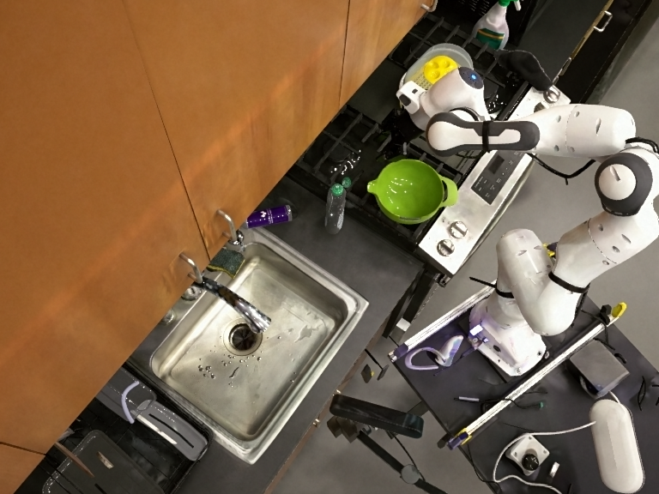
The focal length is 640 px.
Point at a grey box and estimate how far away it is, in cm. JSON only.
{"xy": [605, 372], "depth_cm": 167.6}
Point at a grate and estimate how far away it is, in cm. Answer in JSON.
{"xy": [373, 129], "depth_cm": 191.0}
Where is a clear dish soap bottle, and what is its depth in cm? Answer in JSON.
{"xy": [337, 196], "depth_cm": 170.5}
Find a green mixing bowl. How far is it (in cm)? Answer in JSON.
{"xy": [403, 189], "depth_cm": 182.3}
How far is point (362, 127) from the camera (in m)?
2.00
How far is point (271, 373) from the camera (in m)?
1.84
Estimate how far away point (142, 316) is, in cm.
114.8
